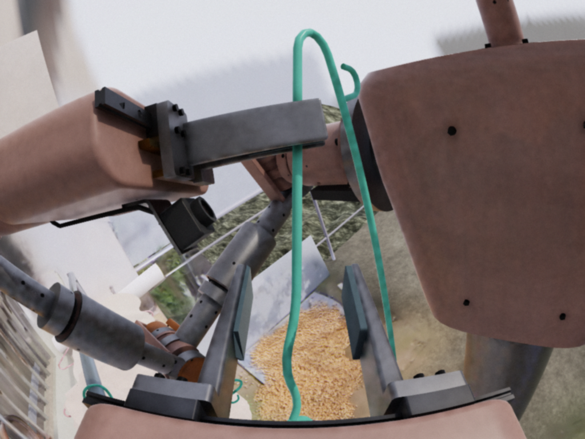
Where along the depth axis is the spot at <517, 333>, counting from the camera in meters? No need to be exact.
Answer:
0.24
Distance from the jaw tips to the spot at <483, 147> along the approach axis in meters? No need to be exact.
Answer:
0.08
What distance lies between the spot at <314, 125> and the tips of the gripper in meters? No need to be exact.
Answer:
0.08
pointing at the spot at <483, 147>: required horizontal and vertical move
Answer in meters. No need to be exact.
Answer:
right by 0.14, up by 0.06
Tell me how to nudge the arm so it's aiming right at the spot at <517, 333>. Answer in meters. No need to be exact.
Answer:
right by 0.24, down by 0.12
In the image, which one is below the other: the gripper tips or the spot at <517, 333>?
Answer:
the spot at <517, 333>
